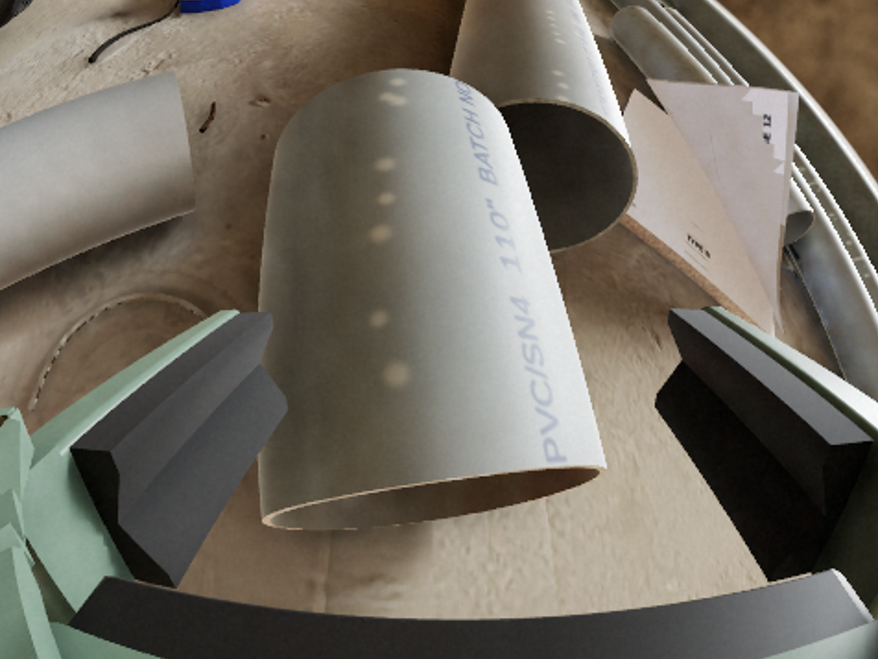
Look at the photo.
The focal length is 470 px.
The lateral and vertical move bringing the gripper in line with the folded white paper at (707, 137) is 8.7 in right and 3.4 in up.
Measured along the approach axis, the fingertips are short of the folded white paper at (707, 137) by 12.8 in.
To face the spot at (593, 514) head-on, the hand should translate 2.5 in right and 5.2 in down.
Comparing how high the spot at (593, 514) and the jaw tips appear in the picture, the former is lower.
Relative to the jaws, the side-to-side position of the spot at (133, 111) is 5.7 in left.
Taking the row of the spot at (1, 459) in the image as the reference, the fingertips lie above it.
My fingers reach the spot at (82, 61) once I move 12.4 in left, 6.9 in up and 8.4 in forward.
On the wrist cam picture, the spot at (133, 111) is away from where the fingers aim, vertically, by 3.2 in up.
